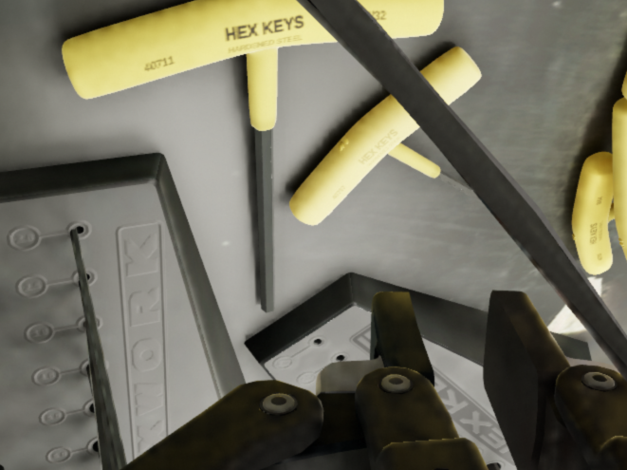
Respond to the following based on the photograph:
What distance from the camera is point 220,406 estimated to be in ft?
0.384

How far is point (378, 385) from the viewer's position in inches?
4.94

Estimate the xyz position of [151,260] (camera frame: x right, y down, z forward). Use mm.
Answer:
(-52, 8, 267)

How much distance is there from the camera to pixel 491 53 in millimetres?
271

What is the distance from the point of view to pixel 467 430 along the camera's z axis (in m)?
0.418

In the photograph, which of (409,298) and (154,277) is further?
(154,277)

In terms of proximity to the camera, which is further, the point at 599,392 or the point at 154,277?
the point at 154,277

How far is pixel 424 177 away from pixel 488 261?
0.259ft

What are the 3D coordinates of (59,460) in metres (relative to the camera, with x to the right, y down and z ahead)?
(-0.095, 0.084, 0.311)

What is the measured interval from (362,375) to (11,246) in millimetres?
147

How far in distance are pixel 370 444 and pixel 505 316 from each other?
0.178ft

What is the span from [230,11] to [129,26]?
0.026m

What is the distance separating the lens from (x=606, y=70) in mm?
297

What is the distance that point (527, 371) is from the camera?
5.54 inches

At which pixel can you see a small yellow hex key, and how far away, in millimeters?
(388, 116), 263 millimeters

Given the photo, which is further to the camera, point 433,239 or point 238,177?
point 433,239

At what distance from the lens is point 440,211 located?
0.329m

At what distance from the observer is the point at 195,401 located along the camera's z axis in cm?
31.7
